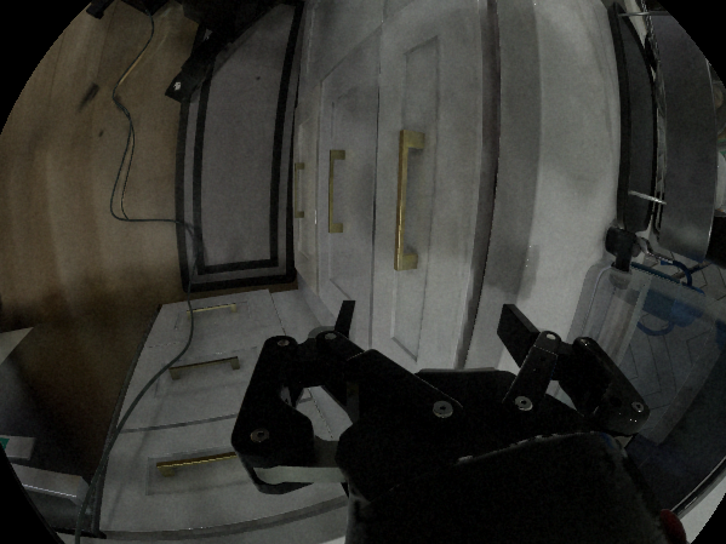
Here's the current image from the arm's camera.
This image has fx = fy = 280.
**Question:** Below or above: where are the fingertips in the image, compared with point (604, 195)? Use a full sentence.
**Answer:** In the image, the fingertips are below point (604, 195).

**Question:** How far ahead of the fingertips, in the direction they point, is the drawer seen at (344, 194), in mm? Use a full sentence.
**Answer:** The axial distance from the jaws to the drawer seen at (344, 194) is 342 mm.

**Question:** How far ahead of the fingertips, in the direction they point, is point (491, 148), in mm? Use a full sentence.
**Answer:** The axial distance from the jaws to point (491, 148) is 74 mm.

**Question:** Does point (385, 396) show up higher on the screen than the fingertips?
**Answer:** No.

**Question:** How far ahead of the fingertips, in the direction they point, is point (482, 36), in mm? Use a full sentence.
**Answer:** The axial distance from the jaws to point (482, 36) is 69 mm.

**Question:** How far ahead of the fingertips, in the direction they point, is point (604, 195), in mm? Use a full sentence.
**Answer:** The axial distance from the jaws to point (604, 195) is 84 mm.

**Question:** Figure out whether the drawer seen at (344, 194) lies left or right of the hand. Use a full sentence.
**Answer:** Horizontally, the drawer seen at (344, 194) is offset from the gripper to the left.

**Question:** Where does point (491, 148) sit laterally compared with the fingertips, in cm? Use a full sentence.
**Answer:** The sideways correction needed to align the end effector with point (491, 148) is 6.3 cm to the right.

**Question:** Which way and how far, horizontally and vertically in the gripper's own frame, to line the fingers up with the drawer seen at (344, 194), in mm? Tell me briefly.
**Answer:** Go 90 mm to the left and 53 mm up.

